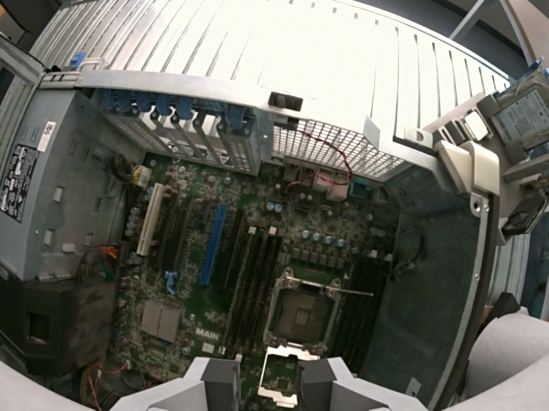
The silver cpu at pixel (468, 121) appears at a camera distance of 12.2 inches.
Pixel (465, 243) lies at roughly 6.2 inches from the camera.
Comparing how far pixel (517, 261) and pixel (488, 159) are from the camera, the farther is pixel (517, 261).
The estimated depth of pixel (201, 342) from the camera is 10.3 inches.
The distance from the camera to pixel (174, 32) exceeds that to pixel (234, 116) by 7.0 inches.
Measured from the camera, pixel (332, 215) is 11.2 inches away.
